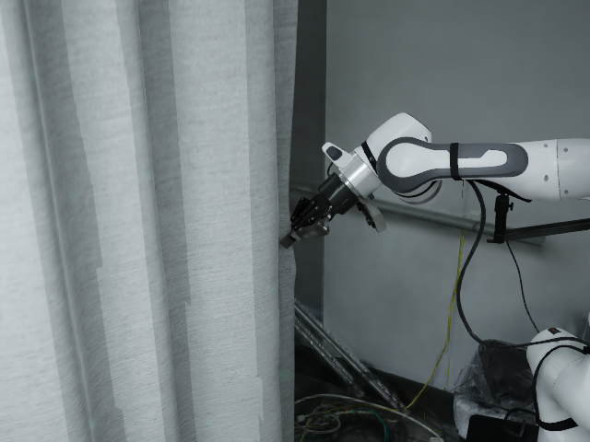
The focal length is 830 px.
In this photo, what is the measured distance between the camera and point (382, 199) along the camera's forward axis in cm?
291.4

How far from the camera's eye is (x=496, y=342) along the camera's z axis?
9.181ft

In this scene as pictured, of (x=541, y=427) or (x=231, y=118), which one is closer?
(x=231, y=118)

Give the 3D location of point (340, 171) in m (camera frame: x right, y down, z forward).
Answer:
(0.088, -0.095, 1.600)

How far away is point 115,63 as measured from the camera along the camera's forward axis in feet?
3.363

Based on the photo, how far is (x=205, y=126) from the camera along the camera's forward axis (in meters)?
1.277

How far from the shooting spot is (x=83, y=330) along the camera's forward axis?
3.725 feet

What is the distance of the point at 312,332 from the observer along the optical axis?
3358mm

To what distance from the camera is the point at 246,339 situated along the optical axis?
147.4 centimetres

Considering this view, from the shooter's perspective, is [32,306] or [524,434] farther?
[524,434]

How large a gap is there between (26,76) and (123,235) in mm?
332

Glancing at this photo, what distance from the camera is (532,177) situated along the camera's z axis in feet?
4.748

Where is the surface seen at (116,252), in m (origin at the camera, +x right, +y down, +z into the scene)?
(-0.243, 0.043, 1.137)

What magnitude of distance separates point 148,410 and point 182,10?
60.0 centimetres

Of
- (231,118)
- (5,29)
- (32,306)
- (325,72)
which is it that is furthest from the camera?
(325,72)

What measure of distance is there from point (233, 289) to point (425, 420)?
199.7 cm

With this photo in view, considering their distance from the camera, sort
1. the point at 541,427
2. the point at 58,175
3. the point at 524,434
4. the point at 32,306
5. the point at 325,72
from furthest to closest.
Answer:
the point at 325,72
the point at 524,434
the point at 541,427
the point at 58,175
the point at 32,306

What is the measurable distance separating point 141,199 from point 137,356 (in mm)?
252

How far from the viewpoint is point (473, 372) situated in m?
2.686

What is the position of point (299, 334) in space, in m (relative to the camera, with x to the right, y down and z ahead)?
(0.017, 0.464, 3.399)

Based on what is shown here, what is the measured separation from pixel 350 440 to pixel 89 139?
91.36 inches

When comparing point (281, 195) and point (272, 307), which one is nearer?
point (272, 307)

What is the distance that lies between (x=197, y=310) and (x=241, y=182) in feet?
0.800
